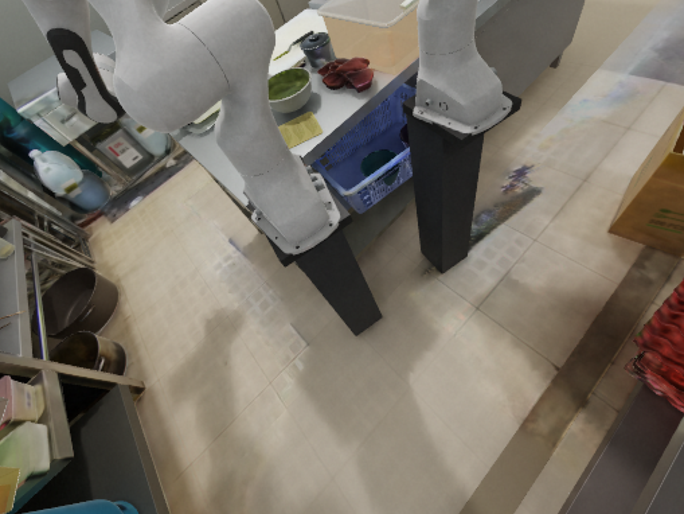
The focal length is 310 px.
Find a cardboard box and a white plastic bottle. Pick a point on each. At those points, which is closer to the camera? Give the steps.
Cardboard box: pixel (675, 218), depth ≈ 105.8 cm
White plastic bottle: pixel (49, 164), depth ≈ 207.1 cm
Compare the depths: 105.8 < 207.1
Closer: cardboard box
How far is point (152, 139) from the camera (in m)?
2.402
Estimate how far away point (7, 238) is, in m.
1.488
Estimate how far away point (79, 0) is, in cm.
61.4
